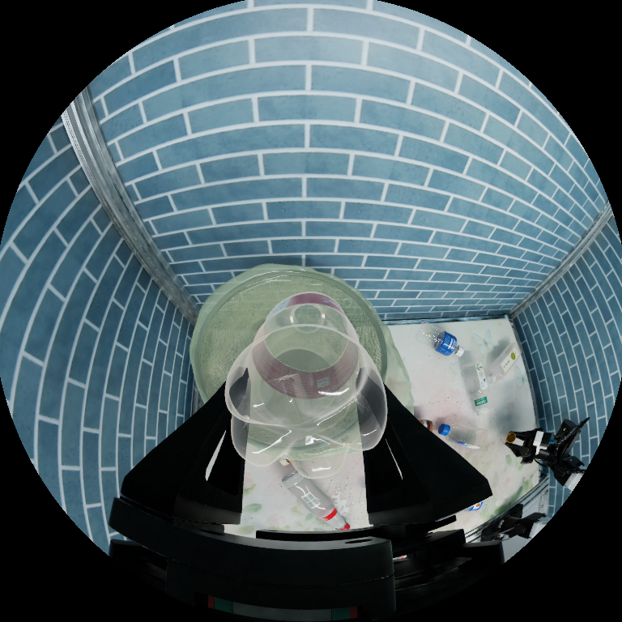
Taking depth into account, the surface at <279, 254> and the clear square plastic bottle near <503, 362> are 73 centimetres apart.
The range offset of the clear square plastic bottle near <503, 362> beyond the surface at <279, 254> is 8 centimetres.
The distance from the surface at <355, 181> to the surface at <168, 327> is 49 centimetres.
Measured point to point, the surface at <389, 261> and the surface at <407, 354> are 29 centimetres apart.
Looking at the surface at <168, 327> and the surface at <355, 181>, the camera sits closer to the surface at <355, 181>.
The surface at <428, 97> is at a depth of 15 centimetres.
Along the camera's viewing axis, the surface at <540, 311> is 51 centimetres out.
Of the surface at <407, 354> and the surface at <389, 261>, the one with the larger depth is the surface at <407, 354>.
